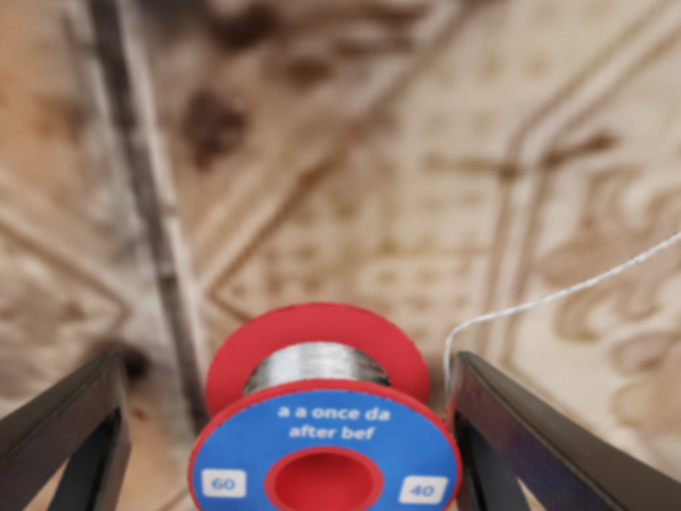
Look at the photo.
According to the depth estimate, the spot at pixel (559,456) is 0.064 metres from the camera.
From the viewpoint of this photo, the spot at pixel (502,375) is 0.091 metres away.
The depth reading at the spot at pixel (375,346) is 0.100 metres.
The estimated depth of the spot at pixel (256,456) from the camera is 0.080 metres.
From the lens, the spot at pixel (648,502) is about 0.056 metres away.
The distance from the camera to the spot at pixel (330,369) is 0.090 metres.
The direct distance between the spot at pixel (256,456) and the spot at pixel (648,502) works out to 0.056 metres.
